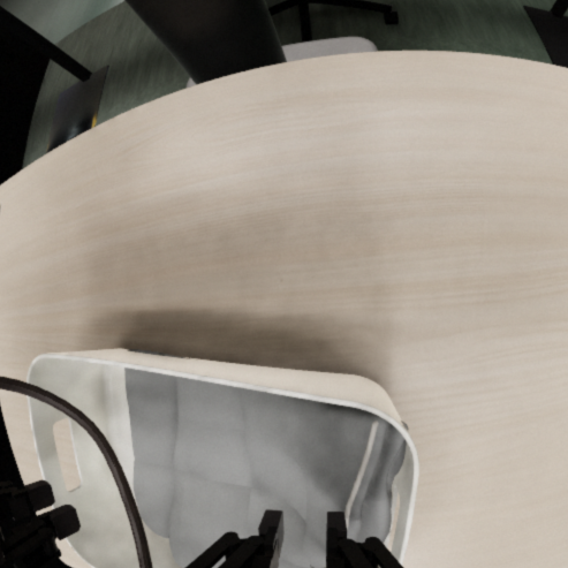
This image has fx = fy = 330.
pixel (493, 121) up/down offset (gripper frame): 26.5cm up
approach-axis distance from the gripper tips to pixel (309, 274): 9.7cm
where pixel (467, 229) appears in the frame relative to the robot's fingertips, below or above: above
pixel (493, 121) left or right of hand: right
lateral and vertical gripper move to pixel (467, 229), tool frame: 11.5cm to the right and 16.8cm up
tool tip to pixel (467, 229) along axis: 8.1cm
